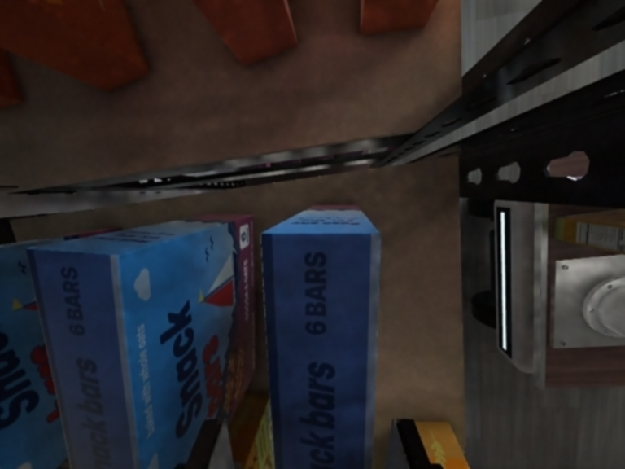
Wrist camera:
For the TCP to aim directly at pixel [2, 79], the required in-plane correction is 0.274 m left and 0.167 m up.
Seen from the gripper's frame, the fingertips reach pixel [77, 354] by moving 0.093 m left, 0.028 m up and 0.011 m forward.
Distance from the claw tips to pixel [233, 165] is estimated at 0.242 m.
